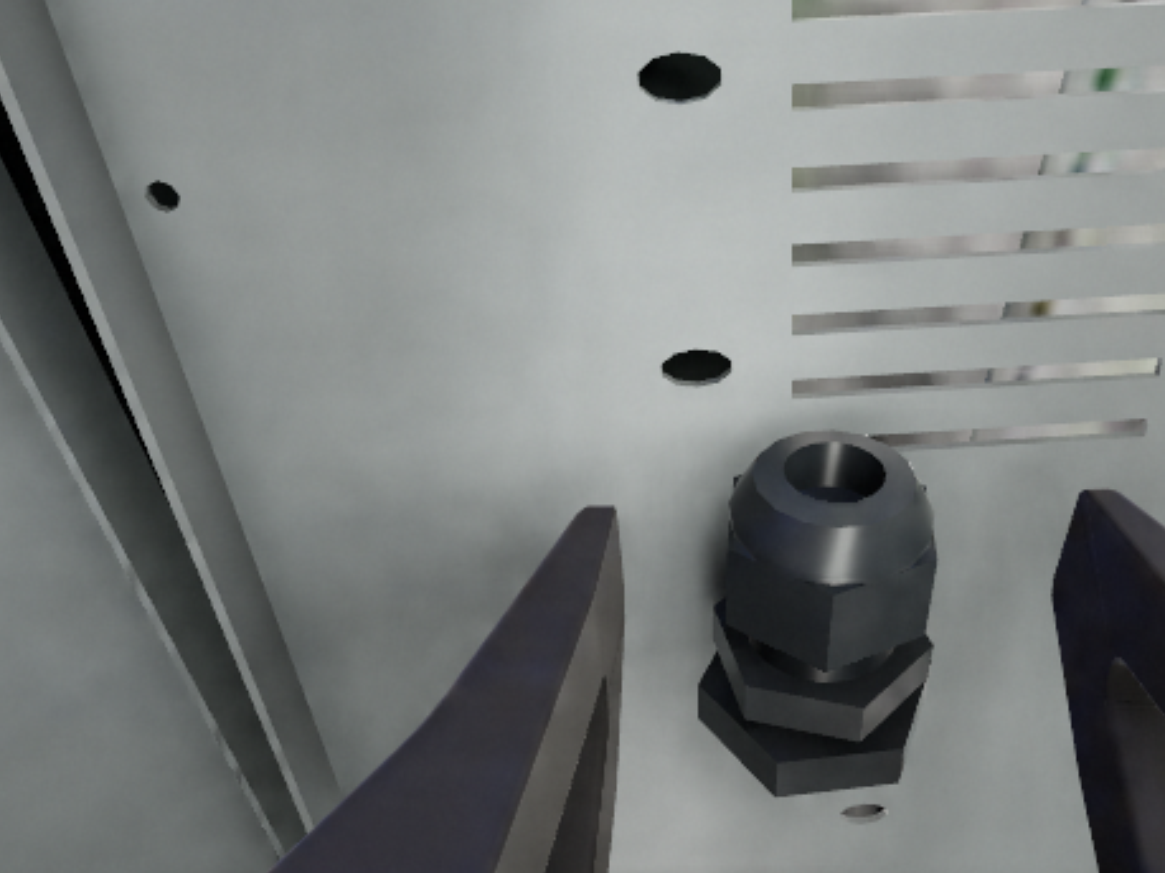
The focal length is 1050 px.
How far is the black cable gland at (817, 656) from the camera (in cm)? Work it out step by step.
Physical size ≈ 3.4 cm
Edges: (795, 793), (855, 434)
Size in pixels = √((855 − 795)² + (793 − 434)²) = 364 px
Depth = focal length × physical size / size in pixels = 1050 × 3.4 / 364 = 9.8 cm
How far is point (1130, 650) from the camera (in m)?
0.081
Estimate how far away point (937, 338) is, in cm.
9.9
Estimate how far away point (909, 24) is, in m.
0.083
